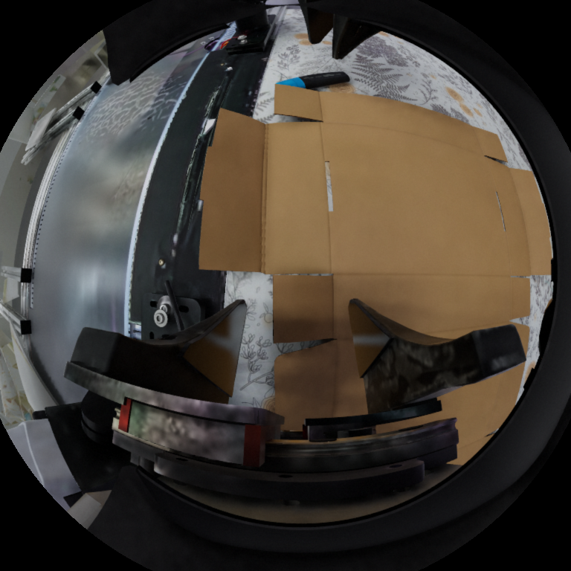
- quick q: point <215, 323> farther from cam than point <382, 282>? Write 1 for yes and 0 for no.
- 0
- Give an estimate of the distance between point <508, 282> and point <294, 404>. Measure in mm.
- 309 mm.
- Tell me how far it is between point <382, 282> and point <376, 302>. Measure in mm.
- 20 mm.
